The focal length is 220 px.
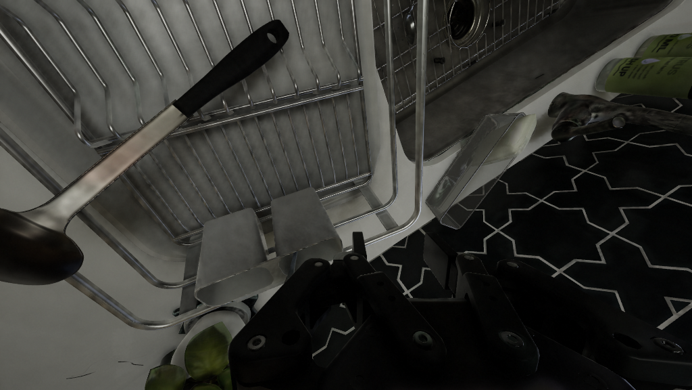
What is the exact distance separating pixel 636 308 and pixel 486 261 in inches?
6.63

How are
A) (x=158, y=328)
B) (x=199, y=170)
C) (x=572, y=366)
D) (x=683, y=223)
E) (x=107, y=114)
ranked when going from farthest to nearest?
(x=683, y=223) → (x=199, y=170) → (x=158, y=328) → (x=107, y=114) → (x=572, y=366)

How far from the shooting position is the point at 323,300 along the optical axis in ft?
0.362

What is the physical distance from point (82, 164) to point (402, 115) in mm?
600

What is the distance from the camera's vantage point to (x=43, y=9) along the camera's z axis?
7.29 inches

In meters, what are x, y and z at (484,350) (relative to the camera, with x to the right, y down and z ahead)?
(0.042, 0.046, 0.067)

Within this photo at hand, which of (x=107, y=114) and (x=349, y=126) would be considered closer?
(x=107, y=114)

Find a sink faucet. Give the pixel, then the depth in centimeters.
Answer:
(591,112), 41.3 centimeters

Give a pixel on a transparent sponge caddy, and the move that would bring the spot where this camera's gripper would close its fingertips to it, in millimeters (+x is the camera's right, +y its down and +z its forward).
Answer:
[474,181], offset (225, -63, 288)

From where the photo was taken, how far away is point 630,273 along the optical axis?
314 millimetres

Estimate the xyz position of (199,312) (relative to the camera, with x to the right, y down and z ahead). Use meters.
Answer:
(-0.158, 0.126, 0.241)

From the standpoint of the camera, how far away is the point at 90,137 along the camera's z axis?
21.8 cm

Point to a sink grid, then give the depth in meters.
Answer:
[495, 24], 0.589 meters

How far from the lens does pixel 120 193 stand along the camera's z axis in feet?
0.869

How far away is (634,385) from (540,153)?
1.975ft

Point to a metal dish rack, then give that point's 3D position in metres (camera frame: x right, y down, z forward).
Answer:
(419, 114), at (0.072, -0.079, 0.220)

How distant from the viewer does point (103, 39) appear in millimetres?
205

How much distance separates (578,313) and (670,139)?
0.633 meters

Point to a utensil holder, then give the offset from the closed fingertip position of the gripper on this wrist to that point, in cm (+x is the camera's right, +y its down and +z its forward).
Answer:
(238, 262), offset (-14.4, 3.3, 6.3)

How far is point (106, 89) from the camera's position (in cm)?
20.3

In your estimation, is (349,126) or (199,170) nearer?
(199,170)

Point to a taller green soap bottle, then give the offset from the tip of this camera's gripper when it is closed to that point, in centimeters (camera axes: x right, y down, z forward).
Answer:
(677,78), offset (54.0, -23.7, 22.2)

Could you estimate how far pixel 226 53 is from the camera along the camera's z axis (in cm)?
24.1
